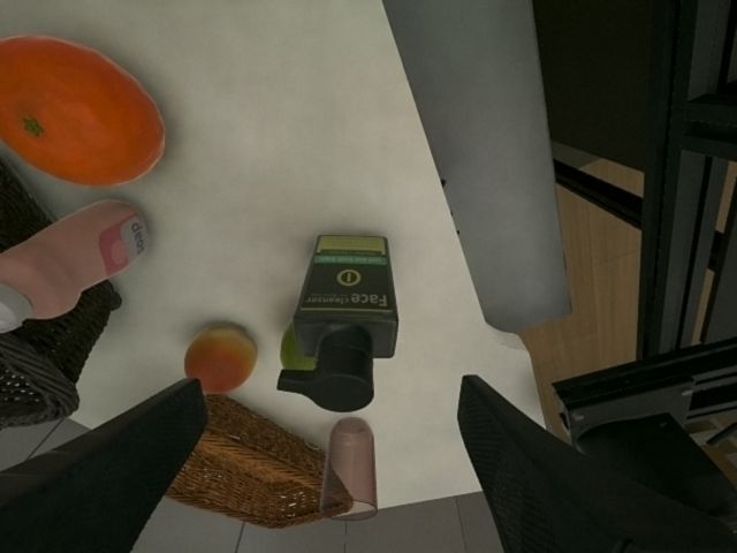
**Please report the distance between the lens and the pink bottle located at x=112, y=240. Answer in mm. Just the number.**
199

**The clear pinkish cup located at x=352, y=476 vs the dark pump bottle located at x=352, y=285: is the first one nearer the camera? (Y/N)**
N

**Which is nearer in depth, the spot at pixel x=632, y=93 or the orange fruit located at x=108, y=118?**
orange fruit located at x=108, y=118

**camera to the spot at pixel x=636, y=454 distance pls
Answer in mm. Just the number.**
278

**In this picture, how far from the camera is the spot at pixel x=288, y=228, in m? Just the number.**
0.239

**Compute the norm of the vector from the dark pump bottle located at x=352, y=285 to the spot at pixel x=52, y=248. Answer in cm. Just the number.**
17.6

